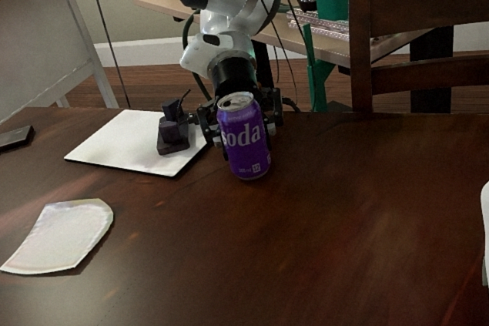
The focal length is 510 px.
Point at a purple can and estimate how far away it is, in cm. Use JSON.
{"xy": [252, 153], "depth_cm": 76.1}
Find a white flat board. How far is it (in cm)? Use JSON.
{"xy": [121, 142], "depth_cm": 101.4}
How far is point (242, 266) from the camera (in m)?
0.65
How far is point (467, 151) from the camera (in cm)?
71.2
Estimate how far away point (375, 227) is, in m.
0.64
